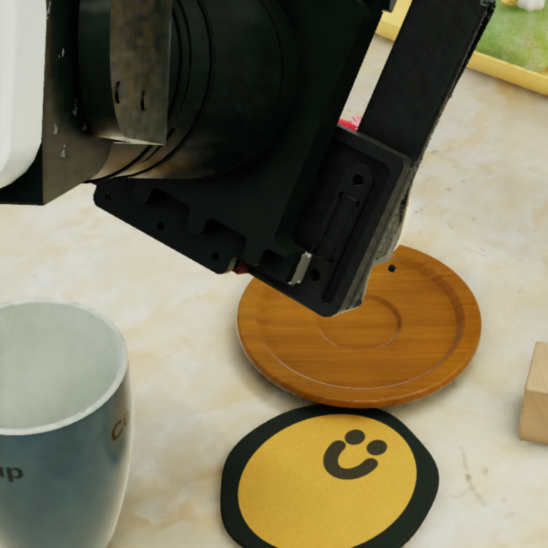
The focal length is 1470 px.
The distance separating the tray near (487, 63) and the spot at (227, 222) is roughly 429 millimetres.
The vector from the spot at (435, 389) to the spot at (7, 34) has a length of 423 millimetres.
In this image, the depth of the tray near (487, 63) is roughly 801 millimetres.
Along the optical axis, the spot at (501, 57) is offset behind the spot at (382, 266) by 131 millimetres.
Given the spot at (469, 516) and the spot at (227, 222), the farther one from the lens is the spot at (469, 516).
Relative to the camera, the spot at (7, 34) sits at a depth of 204 millimetres.
The distance between the lens and the spot at (73, 467) is 499 millimetres.
The distance separating the spot at (501, 57) and the spot at (469, 516) is roughly 321 millimetres.
